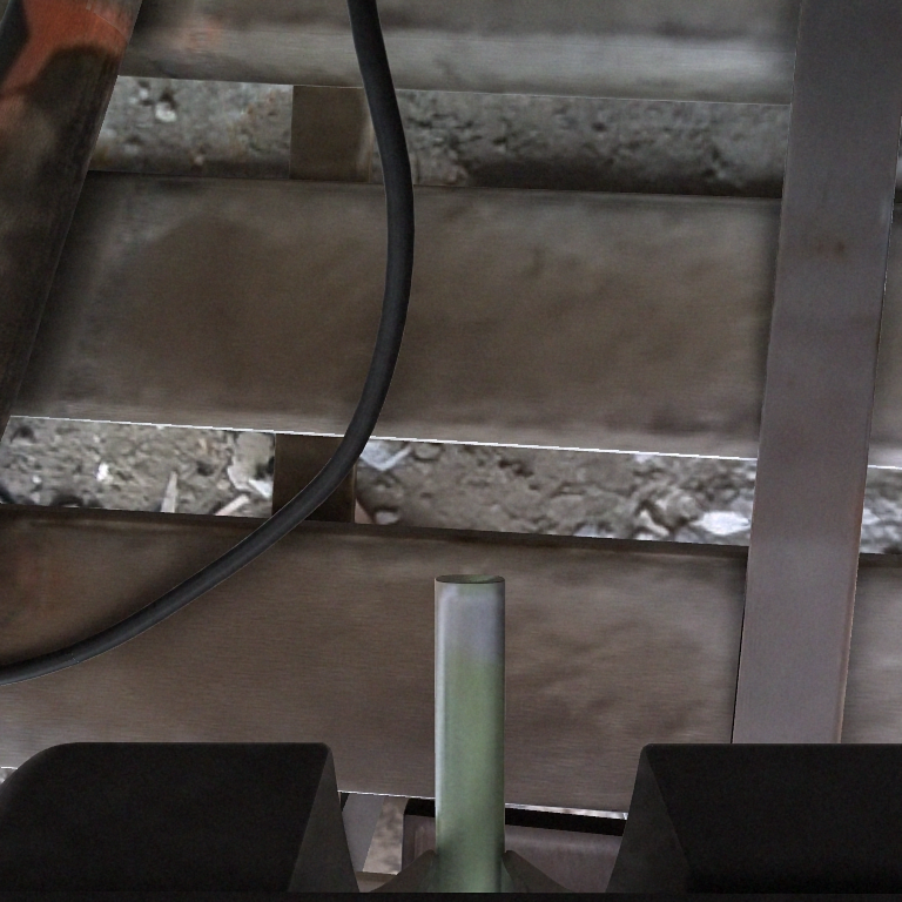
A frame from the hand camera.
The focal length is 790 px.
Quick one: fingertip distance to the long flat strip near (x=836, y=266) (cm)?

16.2 cm

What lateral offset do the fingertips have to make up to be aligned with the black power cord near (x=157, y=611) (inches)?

3.2 in left

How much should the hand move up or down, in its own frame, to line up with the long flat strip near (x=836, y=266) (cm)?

9.8 cm up

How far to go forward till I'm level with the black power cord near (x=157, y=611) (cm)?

6.9 cm

